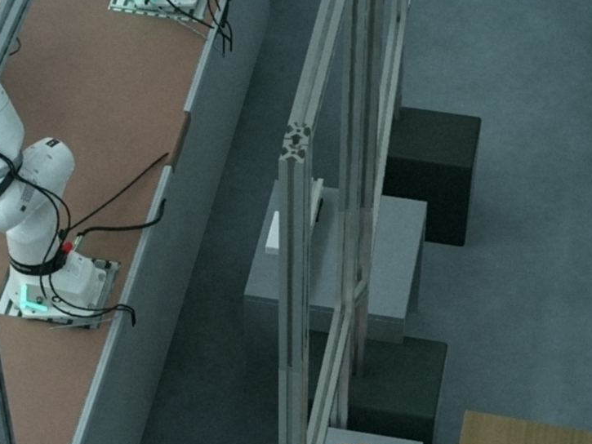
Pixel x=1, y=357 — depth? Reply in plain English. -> Pixel x=1, y=357 sits about 4.13 m away.
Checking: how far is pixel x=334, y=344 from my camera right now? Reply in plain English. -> Somewhere near 4.21 m.
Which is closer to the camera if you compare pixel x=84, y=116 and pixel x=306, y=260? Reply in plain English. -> Pixel x=306, y=260, I think.
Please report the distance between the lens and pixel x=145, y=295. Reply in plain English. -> I'd say 4.54 m.
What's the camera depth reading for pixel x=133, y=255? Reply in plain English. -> Depth: 4.33 m.
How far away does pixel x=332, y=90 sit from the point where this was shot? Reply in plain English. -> Somewhere near 5.75 m.
